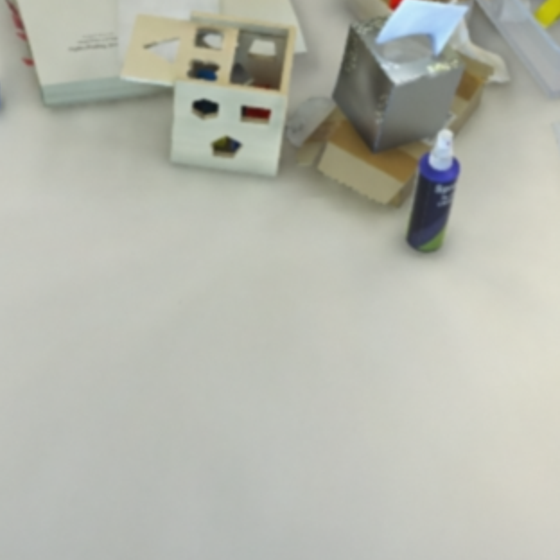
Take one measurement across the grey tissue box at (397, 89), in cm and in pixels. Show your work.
Real span ≈ 15.3 cm
Edges: (339, 69), (450, 108)
Span in the image = √((450 - 339)² + (108 - 69)²) = 118 px
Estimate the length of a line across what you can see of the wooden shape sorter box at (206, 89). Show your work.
Real span ≈ 20.8 cm
Edges: (120, 77), (286, 101)
Span in the image = √((286 - 120)² + (101 - 77)²) = 168 px
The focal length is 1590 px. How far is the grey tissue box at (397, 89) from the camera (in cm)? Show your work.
Distance from the camera = focal length · real span / span in the image = 1590 · 15.3 / 118 = 206.2 cm
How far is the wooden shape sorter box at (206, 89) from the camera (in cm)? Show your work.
Distance from the camera = focal length · real span / span in the image = 1590 · 20.8 / 168 = 196.9 cm
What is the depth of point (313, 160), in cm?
204.7
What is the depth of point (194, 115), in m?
2.005
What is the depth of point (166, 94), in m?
2.153
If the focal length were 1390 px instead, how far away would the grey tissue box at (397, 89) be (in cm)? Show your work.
Distance from the camera = focal length · real span / span in the image = 1390 · 15.3 / 118 = 180.2 cm
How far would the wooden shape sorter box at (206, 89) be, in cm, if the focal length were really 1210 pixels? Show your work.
Distance from the camera = focal length · real span / span in the image = 1210 · 20.8 / 168 = 149.8 cm
